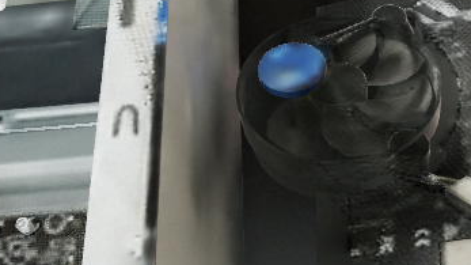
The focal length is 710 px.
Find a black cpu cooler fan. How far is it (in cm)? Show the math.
Position in the image: (373, 118)
Endpoints: (252, 149), (441, 103)
Size in pixels = √((441 − 252)² + (149 − 103)²) = 195 px
Actual size ≈ 7.5 cm
Depth = focal length × actual size ÷ size in pixels = 710 × 7.5 ÷ 195 = 27.3 cm
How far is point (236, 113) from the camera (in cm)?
34.4
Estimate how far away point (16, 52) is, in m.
0.449
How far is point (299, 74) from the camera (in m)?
0.283
